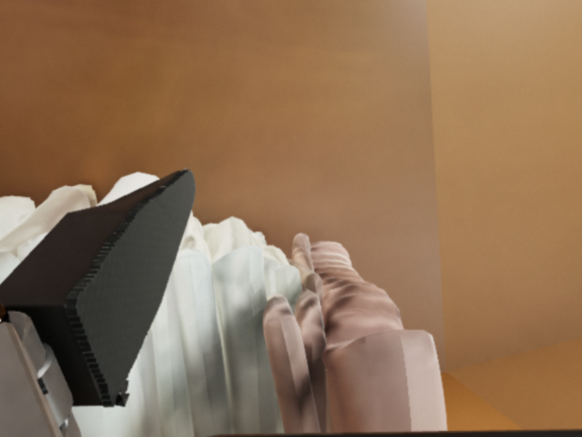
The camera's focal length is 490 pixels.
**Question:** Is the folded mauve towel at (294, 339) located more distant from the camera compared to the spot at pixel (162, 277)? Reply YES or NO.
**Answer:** YES

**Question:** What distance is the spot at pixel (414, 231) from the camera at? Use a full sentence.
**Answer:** From the lens, the spot at pixel (414, 231) is about 69.3 cm away.

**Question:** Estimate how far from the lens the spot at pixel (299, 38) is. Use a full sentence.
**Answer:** The distance from the camera to the spot at pixel (299, 38) comes out to 61.8 cm.

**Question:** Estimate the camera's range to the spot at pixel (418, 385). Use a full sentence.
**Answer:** From where the picture was taken, the spot at pixel (418, 385) is about 26.2 cm away.

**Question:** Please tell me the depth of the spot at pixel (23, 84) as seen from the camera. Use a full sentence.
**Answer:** The estimated depth of the spot at pixel (23, 84) from the camera is 54.7 cm.

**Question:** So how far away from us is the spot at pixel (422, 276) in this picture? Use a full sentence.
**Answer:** The photo places the spot at pixel (422, 276) at a depth of 70.5 cm.

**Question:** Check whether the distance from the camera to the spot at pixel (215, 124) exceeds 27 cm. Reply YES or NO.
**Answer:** YES

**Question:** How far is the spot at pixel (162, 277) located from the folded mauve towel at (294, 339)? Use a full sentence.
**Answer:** The estimated distance from the folded mauve towel at (294, 339) to the spot at pixel (162, 277) is 19.1 cm.

